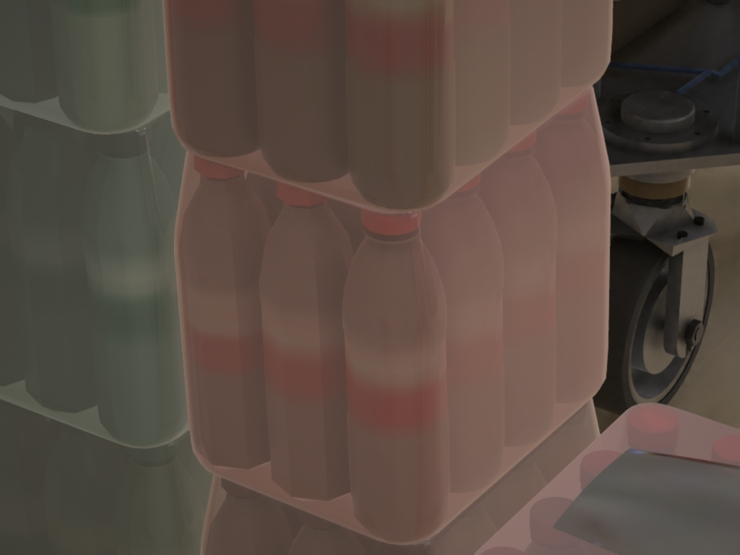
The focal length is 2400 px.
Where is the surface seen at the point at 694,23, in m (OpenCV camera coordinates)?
(0.271, -0.213, 2.011)

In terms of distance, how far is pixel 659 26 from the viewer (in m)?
2.006

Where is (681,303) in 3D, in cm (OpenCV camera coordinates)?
(24.3, 2.1, 187.4)

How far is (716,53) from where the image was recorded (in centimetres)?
195.9

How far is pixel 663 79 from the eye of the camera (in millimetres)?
1916

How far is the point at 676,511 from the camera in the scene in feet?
4.764

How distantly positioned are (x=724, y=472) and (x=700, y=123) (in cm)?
41.5

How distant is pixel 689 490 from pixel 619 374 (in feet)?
1.291

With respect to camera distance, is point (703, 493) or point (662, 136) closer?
point (703, 493)

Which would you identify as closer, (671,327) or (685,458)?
(685,458)

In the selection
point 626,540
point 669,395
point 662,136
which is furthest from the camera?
point 669,395

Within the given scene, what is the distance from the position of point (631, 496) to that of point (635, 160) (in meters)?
0.396

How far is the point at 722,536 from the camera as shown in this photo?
4.689 ft

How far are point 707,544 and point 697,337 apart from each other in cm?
49.4

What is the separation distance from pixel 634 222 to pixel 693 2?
11.13 inches

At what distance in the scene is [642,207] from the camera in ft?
6.070

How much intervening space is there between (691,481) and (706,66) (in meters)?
0.551

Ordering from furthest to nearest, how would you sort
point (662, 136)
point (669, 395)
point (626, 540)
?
point (669, 395)
point (662, 136)
point (626, 540)

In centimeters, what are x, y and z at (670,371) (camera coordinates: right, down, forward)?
(24.6, 7.7, 196.2)

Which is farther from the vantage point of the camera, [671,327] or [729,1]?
[729,1]

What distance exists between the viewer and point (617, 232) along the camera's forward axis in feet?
6.112

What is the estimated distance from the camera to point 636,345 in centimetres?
188.8

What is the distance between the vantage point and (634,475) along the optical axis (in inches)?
58.50
